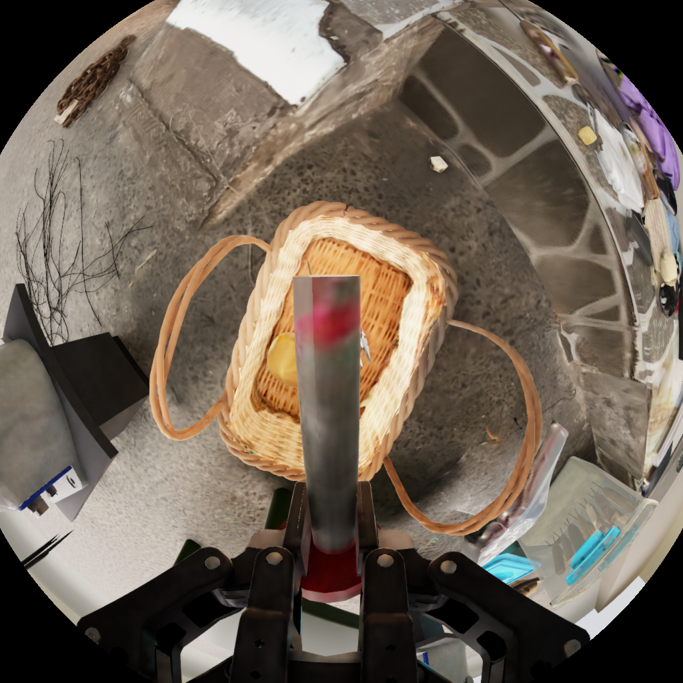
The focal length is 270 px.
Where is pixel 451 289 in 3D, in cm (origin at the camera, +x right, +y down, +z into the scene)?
(8.5, -4.0, 19.1)

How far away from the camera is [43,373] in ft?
0.40

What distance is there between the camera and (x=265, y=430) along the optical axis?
26.8 centimetres

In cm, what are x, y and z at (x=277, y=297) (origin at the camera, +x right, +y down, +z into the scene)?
(-6.3, -4.4, 25.6)

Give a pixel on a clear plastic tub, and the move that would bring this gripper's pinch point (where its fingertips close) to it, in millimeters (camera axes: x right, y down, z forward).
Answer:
[581, 513], offset (445, 247, 170)

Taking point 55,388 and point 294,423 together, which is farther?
point 294,423

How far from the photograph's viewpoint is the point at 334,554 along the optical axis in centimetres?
9.7

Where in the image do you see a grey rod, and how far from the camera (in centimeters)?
(337, 408), 7.6 centimeters

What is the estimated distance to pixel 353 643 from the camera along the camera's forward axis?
20.8 centimetres

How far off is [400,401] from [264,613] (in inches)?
7.48

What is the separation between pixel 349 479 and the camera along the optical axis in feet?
0.28

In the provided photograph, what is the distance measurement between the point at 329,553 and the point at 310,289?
0.382 ft

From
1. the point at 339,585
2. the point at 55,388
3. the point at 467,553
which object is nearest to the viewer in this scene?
the point at 339,585

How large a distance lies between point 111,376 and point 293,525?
326mm

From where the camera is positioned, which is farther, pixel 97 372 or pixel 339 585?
pixel 97 372

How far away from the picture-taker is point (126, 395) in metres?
0.26

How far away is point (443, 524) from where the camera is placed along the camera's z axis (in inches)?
4.66

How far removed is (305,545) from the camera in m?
0.08

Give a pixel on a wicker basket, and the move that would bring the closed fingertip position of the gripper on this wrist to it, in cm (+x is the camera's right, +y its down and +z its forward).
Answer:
[419,280], offset (8.3, -13.1, 15.8)

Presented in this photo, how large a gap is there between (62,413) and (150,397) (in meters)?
0.17
